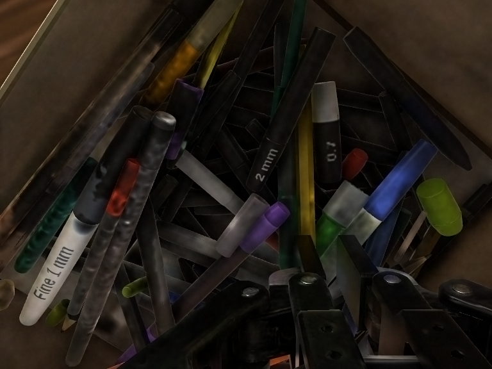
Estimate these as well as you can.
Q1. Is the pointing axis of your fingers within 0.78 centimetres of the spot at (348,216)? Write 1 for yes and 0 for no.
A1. 0

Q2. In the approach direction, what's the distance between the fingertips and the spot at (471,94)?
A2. roughly 2.1 centimetres

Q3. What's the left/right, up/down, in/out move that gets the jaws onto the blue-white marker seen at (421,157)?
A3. 4.0 centimetres to the right, 4.3 centimetres up, 0.7 centimetres forward

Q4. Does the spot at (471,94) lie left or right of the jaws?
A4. right

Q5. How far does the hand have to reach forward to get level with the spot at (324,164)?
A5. roughly 1.7 centimetres

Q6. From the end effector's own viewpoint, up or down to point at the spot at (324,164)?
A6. up

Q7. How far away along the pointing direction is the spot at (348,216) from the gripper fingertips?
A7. roughly 0.9 centimetres

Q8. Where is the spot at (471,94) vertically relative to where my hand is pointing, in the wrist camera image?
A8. 6.8 centimetres up

